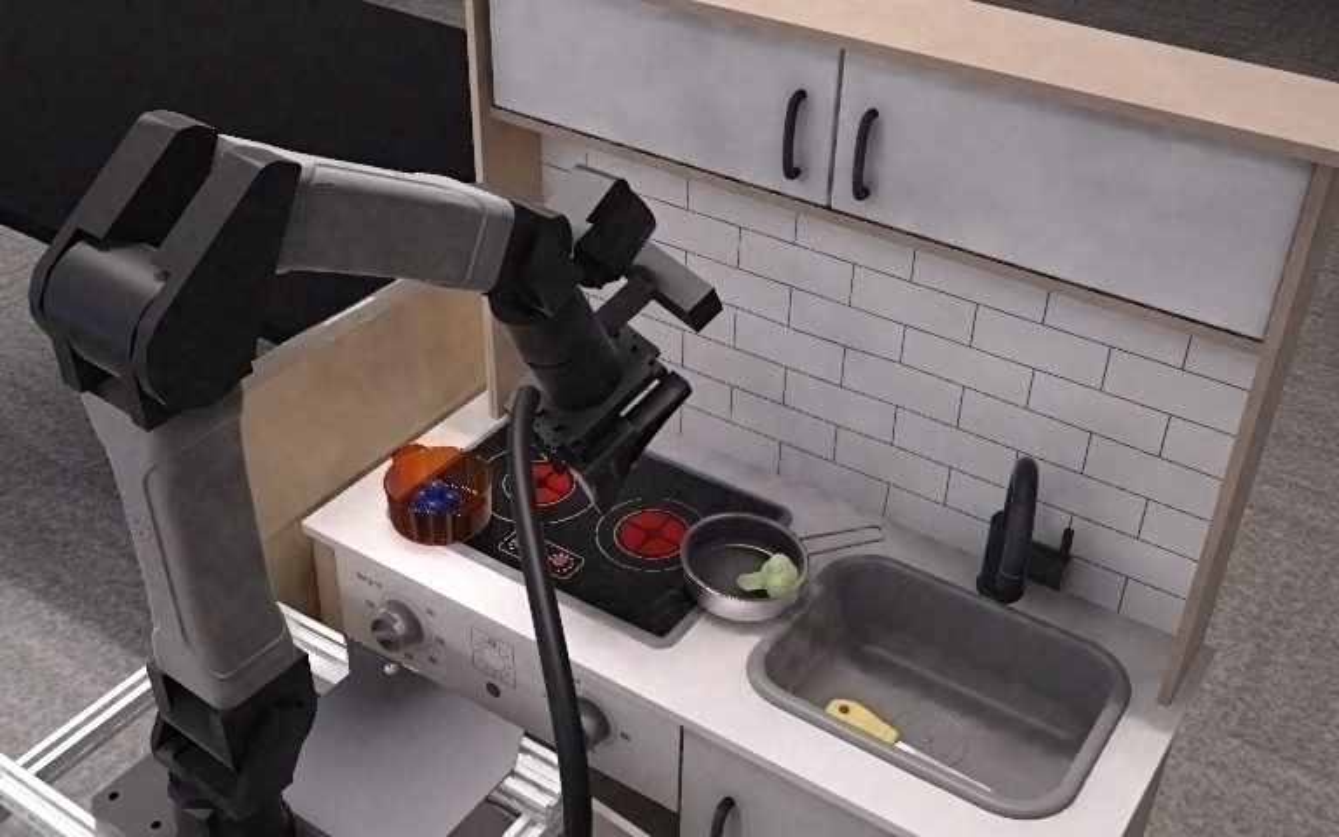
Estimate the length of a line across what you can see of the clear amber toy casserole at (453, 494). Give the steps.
Real size ≈ 8.2 cm
Endpoints: (385, 494), (491, 494)
Apparent size = 491 − 385 = 106 px
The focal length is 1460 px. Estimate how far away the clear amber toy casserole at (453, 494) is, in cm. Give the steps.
Depth = focal length × real size ÷ apparent size = 1460 × 8.2 ÷ 106 = 112.9 cm
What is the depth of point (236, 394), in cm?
71.6
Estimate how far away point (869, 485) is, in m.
1.191
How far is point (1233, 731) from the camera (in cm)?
192.8
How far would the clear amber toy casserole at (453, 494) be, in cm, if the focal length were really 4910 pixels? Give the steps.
Depth = focal length × real size ÷ apparent size = 4910 × 8.2 ÷ 106 = 379.8 cm
